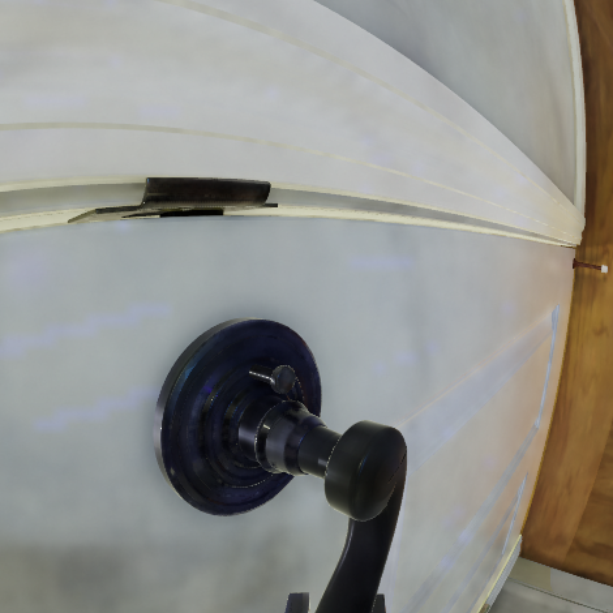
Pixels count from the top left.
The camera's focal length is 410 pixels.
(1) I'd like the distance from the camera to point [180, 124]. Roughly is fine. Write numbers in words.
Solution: nine centimetres
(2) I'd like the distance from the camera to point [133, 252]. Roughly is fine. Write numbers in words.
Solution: nine centimetres
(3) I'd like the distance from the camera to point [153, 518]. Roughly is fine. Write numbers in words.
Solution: ten centimetres
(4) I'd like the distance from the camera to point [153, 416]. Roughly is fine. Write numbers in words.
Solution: ten centimetres
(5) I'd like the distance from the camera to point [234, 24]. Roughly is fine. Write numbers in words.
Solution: nine centimetres
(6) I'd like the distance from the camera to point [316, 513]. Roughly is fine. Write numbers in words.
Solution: sixteen centimetres
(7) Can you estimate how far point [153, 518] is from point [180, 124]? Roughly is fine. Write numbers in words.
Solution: eleven centimetres
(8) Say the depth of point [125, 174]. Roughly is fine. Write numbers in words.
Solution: nine centimetres
